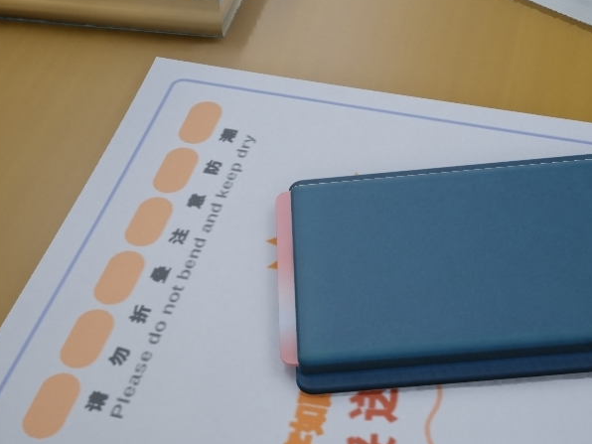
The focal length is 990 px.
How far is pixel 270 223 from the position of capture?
0.827 ft

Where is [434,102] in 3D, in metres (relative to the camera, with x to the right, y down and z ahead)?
(0.039, -0.033, 0.277)

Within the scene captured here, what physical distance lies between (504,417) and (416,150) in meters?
0.082

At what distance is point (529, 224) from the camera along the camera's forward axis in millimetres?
237

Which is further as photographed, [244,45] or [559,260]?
[244,45]

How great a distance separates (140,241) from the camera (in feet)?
0.828

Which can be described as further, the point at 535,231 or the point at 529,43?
the point at 529,43

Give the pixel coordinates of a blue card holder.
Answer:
(489, 259)

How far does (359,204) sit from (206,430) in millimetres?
68

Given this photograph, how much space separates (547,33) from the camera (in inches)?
11.63

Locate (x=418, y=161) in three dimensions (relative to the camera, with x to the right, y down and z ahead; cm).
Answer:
(3.2, -1.6, 26.2)

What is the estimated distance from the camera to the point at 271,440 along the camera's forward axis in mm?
212

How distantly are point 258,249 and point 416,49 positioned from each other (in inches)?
3.50

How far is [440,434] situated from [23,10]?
0.198 metres

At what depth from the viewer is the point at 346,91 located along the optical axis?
0.282m

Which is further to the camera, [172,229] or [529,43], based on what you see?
[529,43]

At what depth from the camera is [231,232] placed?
25.1cm

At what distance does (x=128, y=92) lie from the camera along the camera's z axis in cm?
29.6
